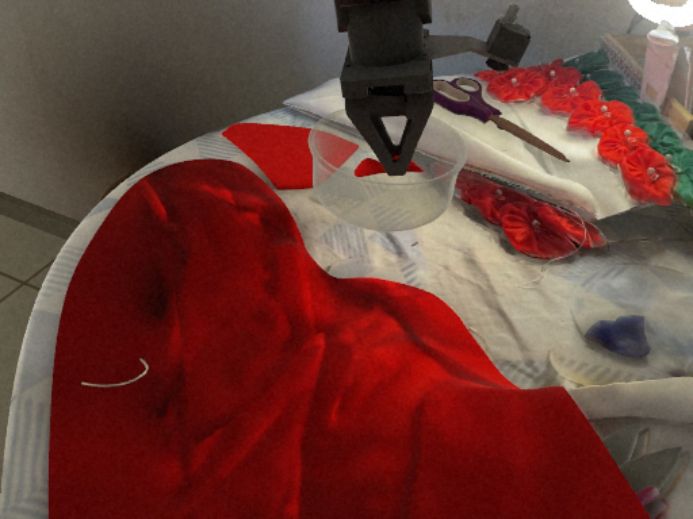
Prompt: Report the depth value at the dark blue scrap seen at (x=621, y=337).
a. 0.73 m
b. 0.46 m
c. 1.15 m
Response: b

Prompt: Which one is farther, camera-wise: the spot at (x=46, y=233) or the purple handled scissors seen at (x=479, y=108)?
a. the spot at (x=46, y=233)
b. the purple handled scissors seen at (x=479, y=108)
Response: a

Prompt: How far off is the spot at (x=325, y=468) from whoever took this picture?
a. 0.12 m
b. 0.20 m
c. 0.34 m
Response: c

Prompt: Tell me how far into the scene the spot at (x=15, y=287) sits, measured from the camera.
a. 3.80 m
b. 1.48 m
c. 2.37 m
Response: b

Prompt: Would you say the spot at (x=435, y=442) or the spot at (x=684, y=193) is farther from the camera?
a. the spot at (x=435, y=442)
b. the spot at (x=684, y=193)
Response: b

Prompt: Range to the spot at (x=483, y=512)?
a. 0.14 m
b. 0.07 m
c. 0.04 m
d. 0.27 m
Response: d

Prompt: Estimate the real-world distance between the dark blue scrap seen at (x=621, y=337) and the purple handled scissors seen at (x=479, y=108).
a. 0.55 m
b. 0.30 m
c. 1.03 m
Response: b

Prompt: Quick one: depth of the spot at (x=497, y=458)?
a. 0.29 m
b. 0.12 m
c. 0.18 m
Response: a

